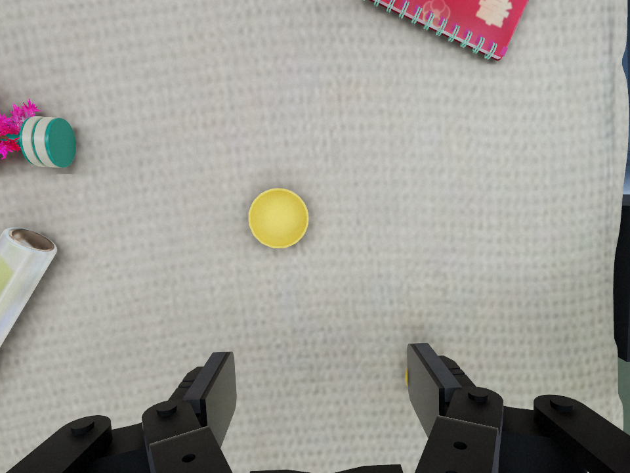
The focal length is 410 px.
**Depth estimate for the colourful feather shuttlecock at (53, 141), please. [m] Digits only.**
0.301

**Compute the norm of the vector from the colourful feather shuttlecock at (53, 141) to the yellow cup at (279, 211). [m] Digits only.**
0.174

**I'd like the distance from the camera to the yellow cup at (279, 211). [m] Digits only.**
0.337

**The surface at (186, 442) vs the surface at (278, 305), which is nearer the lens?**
surface at (186, 442)

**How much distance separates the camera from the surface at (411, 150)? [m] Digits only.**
0.336

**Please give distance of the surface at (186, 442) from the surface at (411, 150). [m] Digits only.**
0.297

